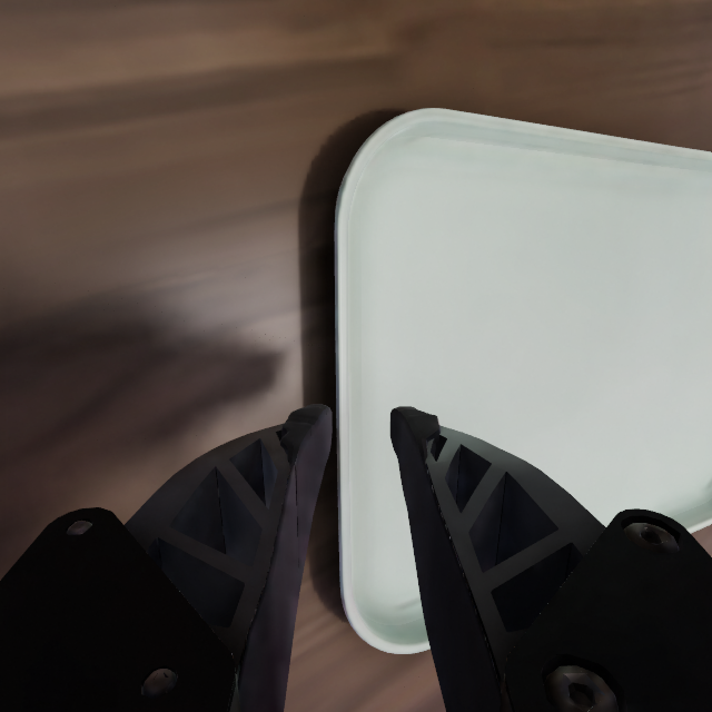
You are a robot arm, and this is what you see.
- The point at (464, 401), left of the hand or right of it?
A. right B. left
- A.
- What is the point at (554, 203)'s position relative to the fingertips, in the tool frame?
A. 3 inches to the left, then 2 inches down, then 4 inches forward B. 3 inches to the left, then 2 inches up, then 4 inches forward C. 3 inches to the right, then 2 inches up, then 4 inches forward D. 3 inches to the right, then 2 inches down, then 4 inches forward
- C.
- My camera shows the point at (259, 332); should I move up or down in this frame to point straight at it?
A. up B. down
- A.
